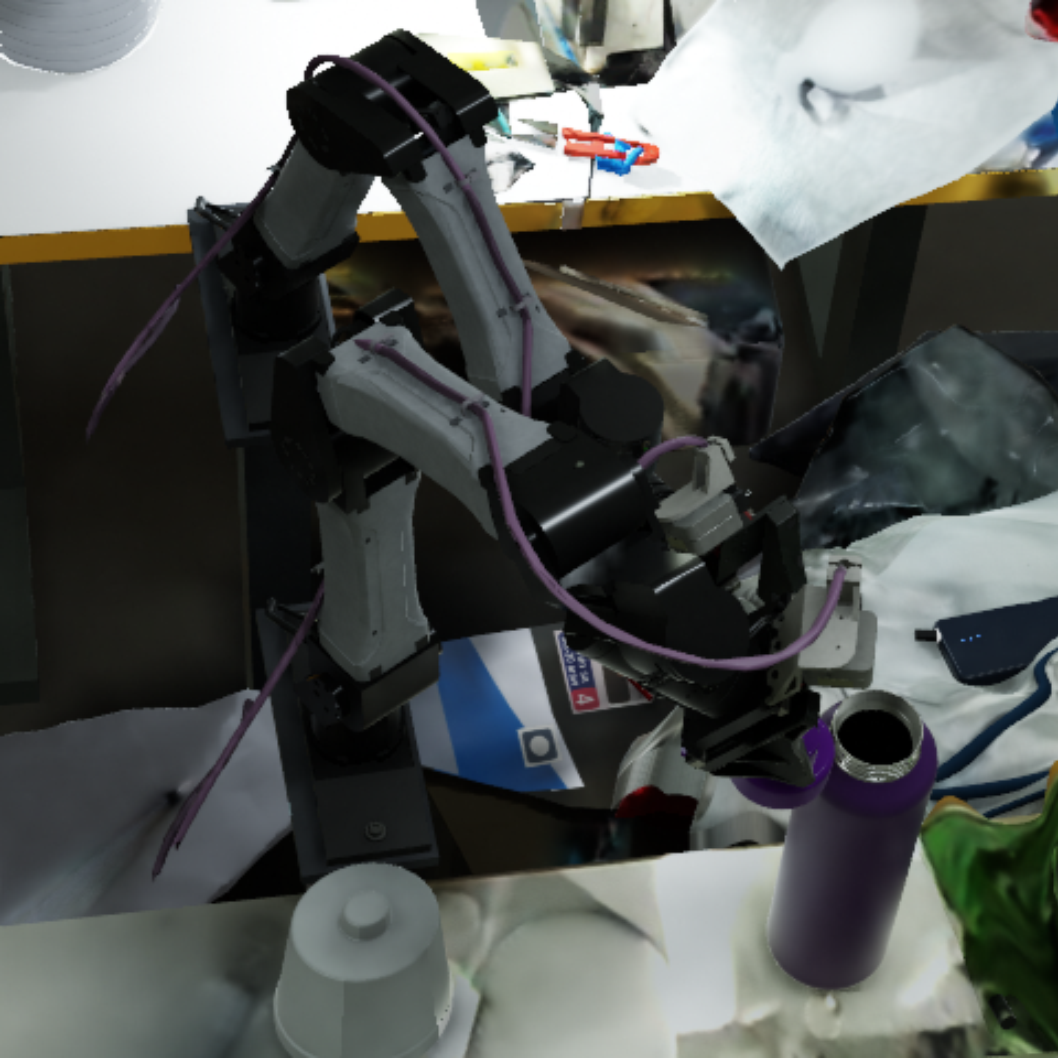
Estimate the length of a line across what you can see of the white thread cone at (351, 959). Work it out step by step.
Real size ≈ 11.2 cm
Endpoints: (284, 959), (447, 959)
Apparent size = 447 - 284 = 163 px
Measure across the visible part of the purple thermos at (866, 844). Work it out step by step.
Real size ≈ 8.7 cm
Endpoints: (789, 822), (912, 857)
Apparent size = √((912 - 789)² + (857 - 822)²) = 128 px
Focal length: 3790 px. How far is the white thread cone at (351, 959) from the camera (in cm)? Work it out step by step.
Depth = focal length × real size / apparent size = 3790 × 11.2 / 163 = 260.4 cm
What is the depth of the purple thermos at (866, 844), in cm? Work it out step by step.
Depth = focal length × real size / apparent size = 3790 × 8.7 / 128 = 257.6 cm
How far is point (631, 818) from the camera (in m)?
3.033
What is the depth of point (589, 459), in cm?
221.4
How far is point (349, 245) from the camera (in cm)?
280.3
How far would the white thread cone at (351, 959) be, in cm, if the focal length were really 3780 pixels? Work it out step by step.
Depth = focal length × real size / apparent size = 3780 × 11.2 / 163 = 259.7 cm
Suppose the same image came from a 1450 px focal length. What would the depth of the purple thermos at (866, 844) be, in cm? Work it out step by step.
Depth = focal length × real size / apparent size = 1450 × 8.7 / 128 = 98.6 cm
